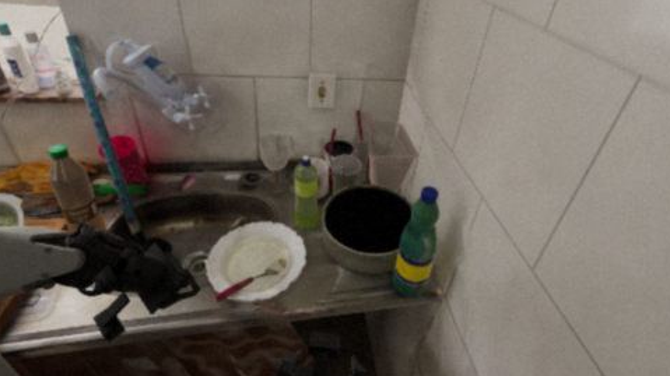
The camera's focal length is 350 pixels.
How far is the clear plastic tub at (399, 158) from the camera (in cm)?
97.9
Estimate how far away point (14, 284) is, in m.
0.428
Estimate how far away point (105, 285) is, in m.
0.516
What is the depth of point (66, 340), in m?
0.667
